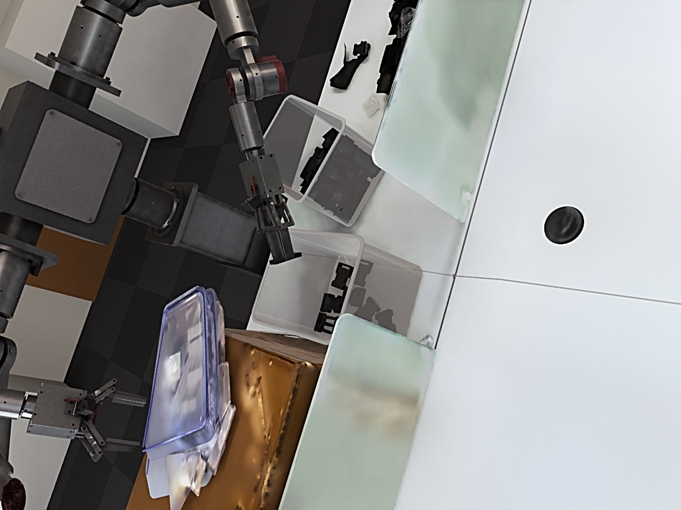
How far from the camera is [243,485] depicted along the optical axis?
898mm

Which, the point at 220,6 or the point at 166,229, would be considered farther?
the point at 166,229

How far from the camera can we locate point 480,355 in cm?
104.1

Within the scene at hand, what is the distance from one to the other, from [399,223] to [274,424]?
565 mm

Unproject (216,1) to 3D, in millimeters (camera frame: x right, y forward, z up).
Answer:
(-241, 1108, 493)

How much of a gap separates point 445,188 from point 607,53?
0.382m

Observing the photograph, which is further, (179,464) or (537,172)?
(537,172)

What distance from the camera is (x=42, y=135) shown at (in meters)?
1.205

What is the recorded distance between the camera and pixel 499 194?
1120 mm

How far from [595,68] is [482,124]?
0.738 ft

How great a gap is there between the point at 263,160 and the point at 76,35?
1.767 feet

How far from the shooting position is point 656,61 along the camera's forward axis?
0.981 metres

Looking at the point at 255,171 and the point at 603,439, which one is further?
the point at 255,171

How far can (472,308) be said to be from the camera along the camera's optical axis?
1082mm

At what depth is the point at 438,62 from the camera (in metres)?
1.047

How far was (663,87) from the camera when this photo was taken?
3.146 ft

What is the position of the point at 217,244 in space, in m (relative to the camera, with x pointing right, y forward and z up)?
(-0.330, 1.531, 0.029)
